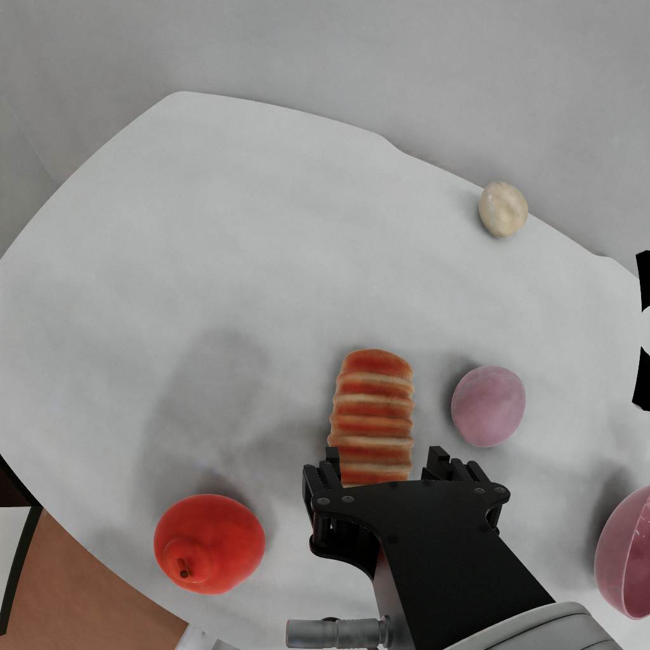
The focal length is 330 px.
Prompt: Give me the range from the camera to the beige lumpy ball at 502,199.
(A) 20.9 cm (B) 30.8 cm
Response: B

Prompt: In this picture, how far from the camera is point 294,491?
(A) 23.2 cm (B) 12.0 cm
Response: A

Prompt: From this vantage point, how far off is the red round fruit at 223,551?
(A) 40.5 cm (B) 25.0 cm (C) 15.5 cm (D) 9.6 cm
Response: C

Prompt: What's the depth to point 2,204?
(A) 215.9 cm (B) 136.6 cm (C) 86.4 cm (D) 341.2 cm
Response: C

